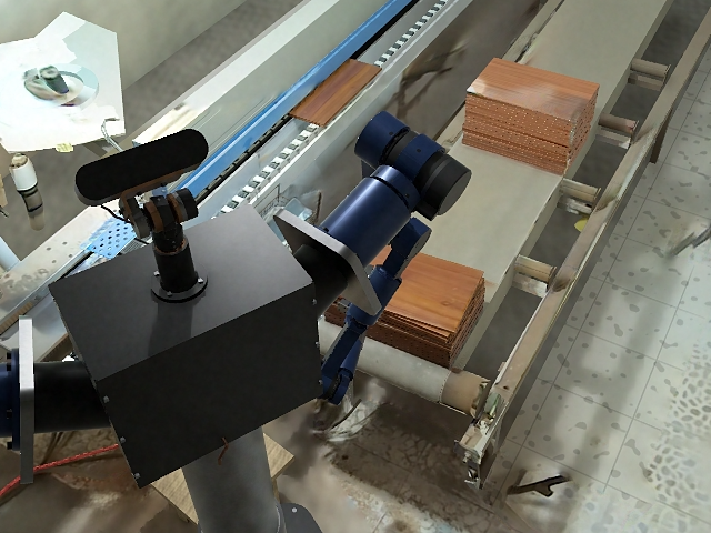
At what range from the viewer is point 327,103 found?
2522mm

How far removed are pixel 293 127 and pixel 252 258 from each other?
1535mm

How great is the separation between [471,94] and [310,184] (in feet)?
2.026

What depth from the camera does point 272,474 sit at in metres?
2.341

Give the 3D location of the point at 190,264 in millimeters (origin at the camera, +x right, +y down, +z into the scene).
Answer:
(-203, -2, 990)

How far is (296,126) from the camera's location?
8.312 ft

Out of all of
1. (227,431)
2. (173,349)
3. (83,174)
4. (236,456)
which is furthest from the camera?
(236,456)

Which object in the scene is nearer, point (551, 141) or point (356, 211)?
point (356, 211)

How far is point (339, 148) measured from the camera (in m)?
2.860

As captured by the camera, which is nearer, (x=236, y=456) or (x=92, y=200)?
(x=92, y=200)

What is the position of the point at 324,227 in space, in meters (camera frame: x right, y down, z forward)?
(-0.043, -0.056, 1.141)

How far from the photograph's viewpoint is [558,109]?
251.5 cm

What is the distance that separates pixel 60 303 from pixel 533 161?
1936 millimetres

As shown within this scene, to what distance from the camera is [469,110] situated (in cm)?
265.3

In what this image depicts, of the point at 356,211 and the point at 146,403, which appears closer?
the point at 146,403

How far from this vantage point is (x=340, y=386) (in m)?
1.607

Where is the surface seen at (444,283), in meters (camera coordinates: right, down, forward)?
(0.232, 0.045, 2.091)

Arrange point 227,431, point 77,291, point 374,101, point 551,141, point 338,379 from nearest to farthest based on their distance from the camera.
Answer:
point 77,291
point 227,431
point 338,379
point 551,141
point 374,101

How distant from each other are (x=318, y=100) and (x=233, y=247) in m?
1.552

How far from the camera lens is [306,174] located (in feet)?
8.891

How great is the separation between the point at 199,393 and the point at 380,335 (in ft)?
3.660

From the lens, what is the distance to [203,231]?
3.569ft

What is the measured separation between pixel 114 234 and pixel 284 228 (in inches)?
39.65
